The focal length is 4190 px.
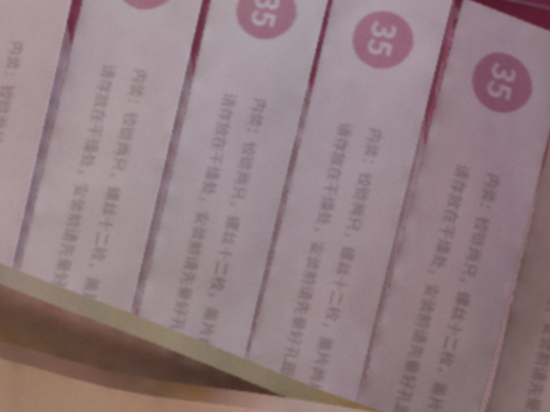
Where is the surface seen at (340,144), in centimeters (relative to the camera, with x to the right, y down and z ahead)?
(1.5, -1.4, 97.2)

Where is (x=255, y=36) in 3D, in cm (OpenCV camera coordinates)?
(-0.5, -4.0, 98.1)

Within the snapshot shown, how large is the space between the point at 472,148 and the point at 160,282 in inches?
3.10

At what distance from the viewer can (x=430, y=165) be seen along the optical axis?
3.183 feet

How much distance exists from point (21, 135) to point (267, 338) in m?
0.07

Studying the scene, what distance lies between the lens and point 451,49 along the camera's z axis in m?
0.98

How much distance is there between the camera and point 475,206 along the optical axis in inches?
38.04

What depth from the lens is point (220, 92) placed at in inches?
38.42

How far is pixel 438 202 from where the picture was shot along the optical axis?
3.172 feet

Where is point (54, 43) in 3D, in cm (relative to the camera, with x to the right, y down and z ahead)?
(-5.1, -3.8, 97.9)

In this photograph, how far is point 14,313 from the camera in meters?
0.85

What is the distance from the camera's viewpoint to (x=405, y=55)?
3.211 feet

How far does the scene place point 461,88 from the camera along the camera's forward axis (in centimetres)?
97.6

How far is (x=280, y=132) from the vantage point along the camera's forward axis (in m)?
0.97
